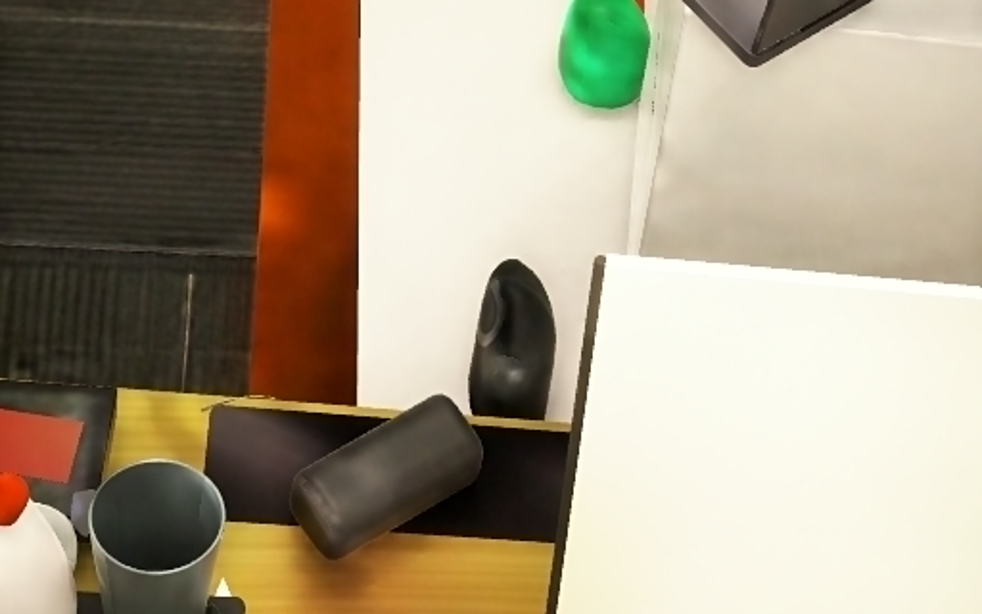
the dark flask size along longest axis (centimeters) = 13
breadth of the dark flask (centimeters) = 7
the dark flask camera depth (centimeters) = 231
